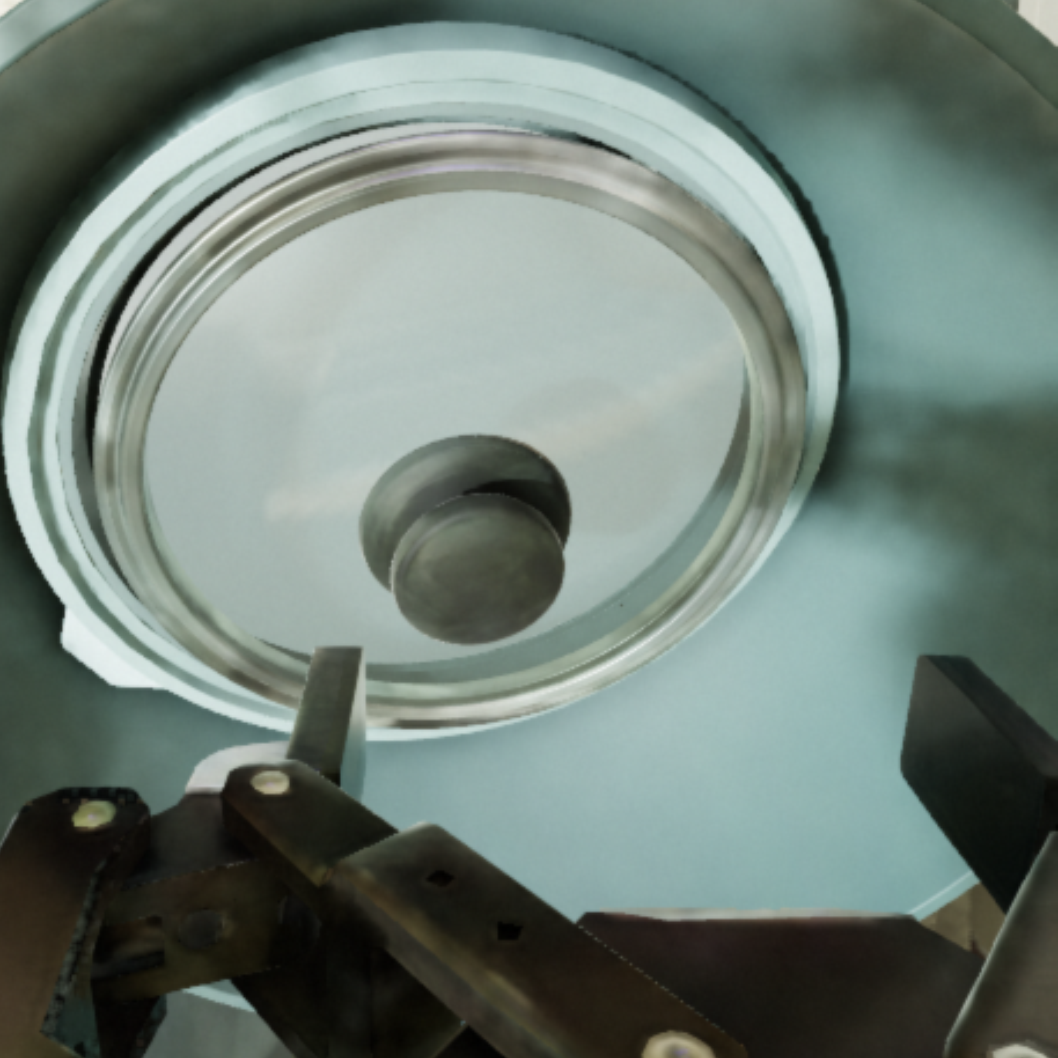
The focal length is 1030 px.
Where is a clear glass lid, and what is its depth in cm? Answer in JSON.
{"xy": [522, 508], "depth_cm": 24.3}
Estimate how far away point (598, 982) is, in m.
0.081
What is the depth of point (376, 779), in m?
0.349
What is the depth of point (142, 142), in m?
0.209
